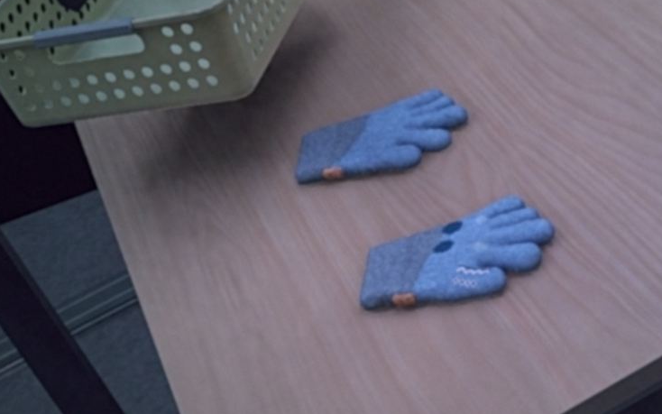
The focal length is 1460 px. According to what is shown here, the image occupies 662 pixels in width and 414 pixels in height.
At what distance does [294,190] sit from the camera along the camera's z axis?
109.6 centimetres

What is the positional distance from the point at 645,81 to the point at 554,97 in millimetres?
68

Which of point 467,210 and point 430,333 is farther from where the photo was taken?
point 467,210

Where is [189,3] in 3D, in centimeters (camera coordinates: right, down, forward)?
(-11.8, -17.0, 121.9)

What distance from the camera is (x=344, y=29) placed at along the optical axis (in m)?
1.267

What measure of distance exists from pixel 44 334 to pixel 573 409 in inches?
27.00

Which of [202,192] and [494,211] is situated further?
[202,192]

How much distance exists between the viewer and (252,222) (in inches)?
42.71

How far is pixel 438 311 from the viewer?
91.9cm

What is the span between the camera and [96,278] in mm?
2316

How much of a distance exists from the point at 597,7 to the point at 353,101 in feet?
0.680

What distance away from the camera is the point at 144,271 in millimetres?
1090

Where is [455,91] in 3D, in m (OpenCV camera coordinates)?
(0.096, -0.089, 1.115)

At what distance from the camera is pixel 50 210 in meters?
2.546

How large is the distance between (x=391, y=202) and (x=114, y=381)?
1.136 m

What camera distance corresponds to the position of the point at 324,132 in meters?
1.120

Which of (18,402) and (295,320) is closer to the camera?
(295,320)

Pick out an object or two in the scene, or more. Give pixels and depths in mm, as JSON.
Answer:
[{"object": "light green plastic basket", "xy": [137, 33], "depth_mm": 1019}, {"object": "plain light blue glove", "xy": [318, 158], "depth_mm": 1094}]
